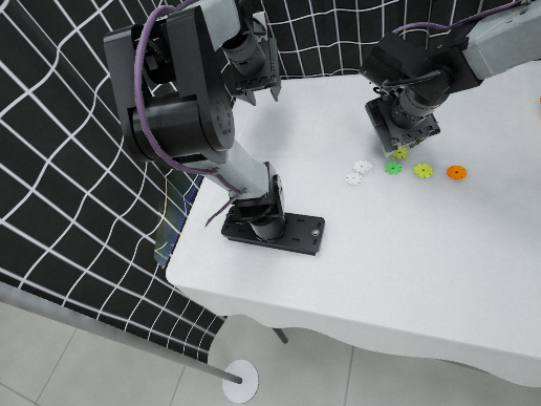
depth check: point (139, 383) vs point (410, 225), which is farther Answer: Point (139, 383), by depth.
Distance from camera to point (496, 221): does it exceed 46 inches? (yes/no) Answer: no
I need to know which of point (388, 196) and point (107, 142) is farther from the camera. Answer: point (388, 196)
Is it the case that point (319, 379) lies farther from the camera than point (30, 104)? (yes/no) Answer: yes
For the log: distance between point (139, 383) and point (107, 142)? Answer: 44.8 inches or so.
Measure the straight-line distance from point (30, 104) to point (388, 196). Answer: 23.8 inches
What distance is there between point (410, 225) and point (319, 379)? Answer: 31.7 inches
